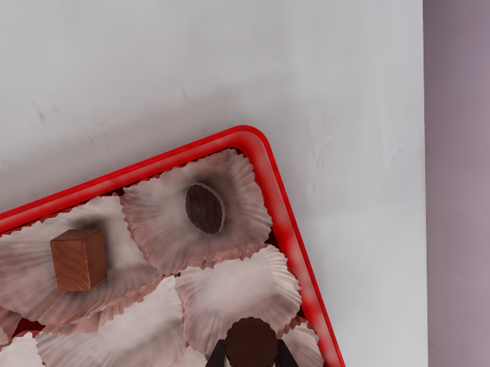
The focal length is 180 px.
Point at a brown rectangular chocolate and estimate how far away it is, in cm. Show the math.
Pixel: (84, 269)
Edge pixels: (75, 229), (82, 290)
Size in pixels = √((82 - 75)² + (290 - 229)²) = 61 px
Physical size ≈ 3.7 cm
Depth = focal length × physical size / size in pixels = 180 × 3.7 / 61 = 10.9 cm
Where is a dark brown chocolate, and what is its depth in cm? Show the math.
Pixel: (254, 346)
Edge pixels: (228, 362), (277, 340)
Size in pixels = √((277 - 228)² + (362 - 340)²) = 54 px
Physical size ≈ 2.4 cm
Depth = focal length × physical size / size in pixels = 180 × 2.4 / 54 = 8.0 cm
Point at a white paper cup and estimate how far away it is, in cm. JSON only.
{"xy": [5, 253], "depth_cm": 10.7}
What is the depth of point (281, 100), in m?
0.135
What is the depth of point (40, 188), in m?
0.120
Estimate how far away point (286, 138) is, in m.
0.139
